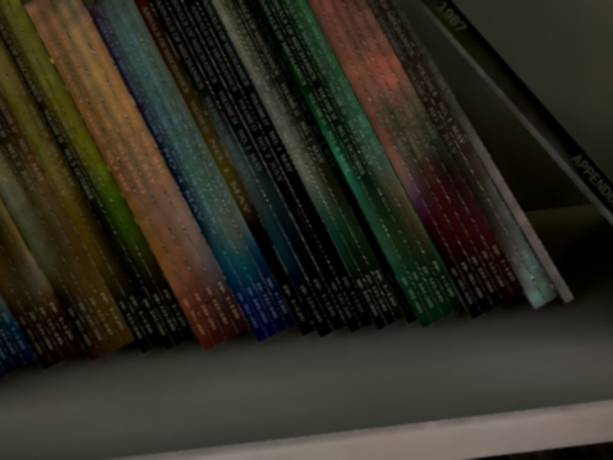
Operator: Report the depth value at the spot at pixel [254, 335]. Report lengths in inches.
Robot: Close to 48.6 inches.
Operator: In this picture, how far from the camera is the large black leaning book at [582, 175] (inches)?
Robot: It's 45.7 inches away.
Operator: How far into the scene is the orange magazines at [84, 79], counting from the camera (inches)?
Robot: The depth is 45.8 inches.
Operator: What's the distance to the spot at pixel [276, 446] from the camera position (inches)?
Robot: About 44.0 inches.
